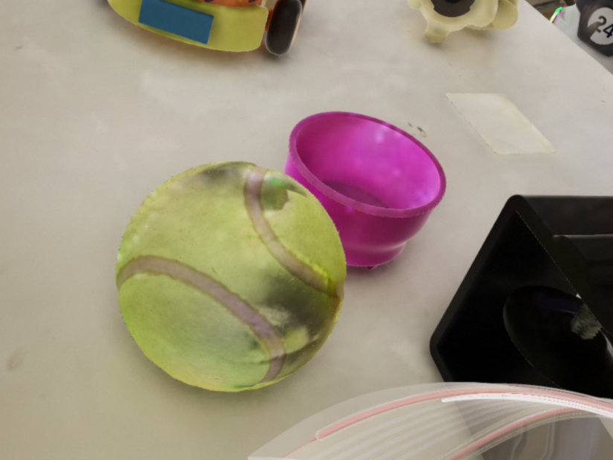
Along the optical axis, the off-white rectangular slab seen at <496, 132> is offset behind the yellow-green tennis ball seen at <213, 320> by 19.7 centimeters.
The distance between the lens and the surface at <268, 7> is 42.2 centimeters.
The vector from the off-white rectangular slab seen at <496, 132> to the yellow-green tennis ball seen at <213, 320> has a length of 23.9 centimeters.
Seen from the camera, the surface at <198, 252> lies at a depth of 18.5 centimeters.
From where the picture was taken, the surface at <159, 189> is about 20.5 centimeters away.
